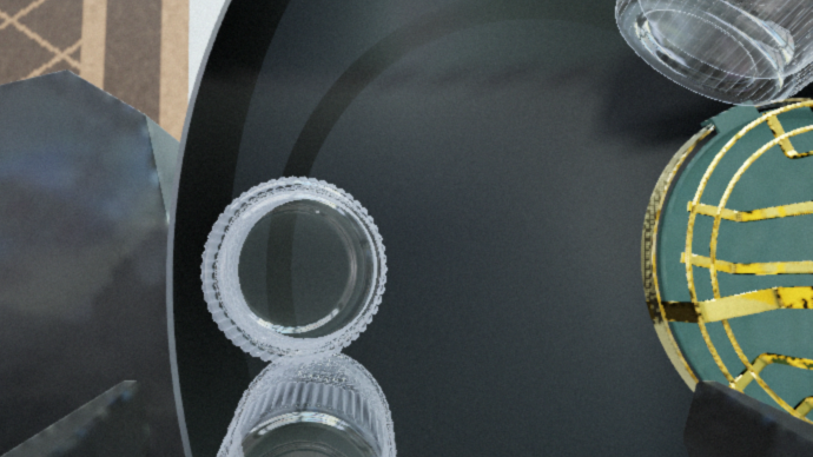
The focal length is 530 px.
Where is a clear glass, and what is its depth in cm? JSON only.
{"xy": [290, 306], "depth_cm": 18.7}
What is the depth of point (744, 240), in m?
0.295
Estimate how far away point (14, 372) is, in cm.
44.7
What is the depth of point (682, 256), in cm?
26.5
